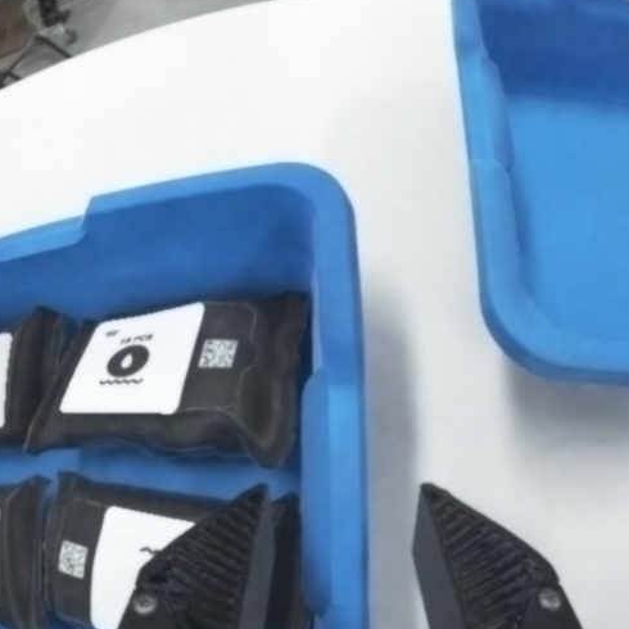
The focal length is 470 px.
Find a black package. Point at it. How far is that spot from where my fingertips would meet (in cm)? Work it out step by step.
Where the fingertips would meet: at (343, 515), depth ≈ 12.9 cm
Black package: at (213, 378), depth ≈ 18.5 cm
Forward = object depth − fingertip depth = 18.5 − 12.9 = 5.6 cm
Right of the fingertips ≈ -5.1 cm
Down from the fingertips ≈ -3.7 cm
Distance = √(forward² + right² + down²) = √(5.6² + (-5.1)² + (-3.7)²) = 8.4 cm
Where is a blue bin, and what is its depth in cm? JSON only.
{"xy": [598, 114], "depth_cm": 24.2}
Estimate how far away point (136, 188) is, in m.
0.176
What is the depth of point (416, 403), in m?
0.206
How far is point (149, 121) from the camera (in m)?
0.313
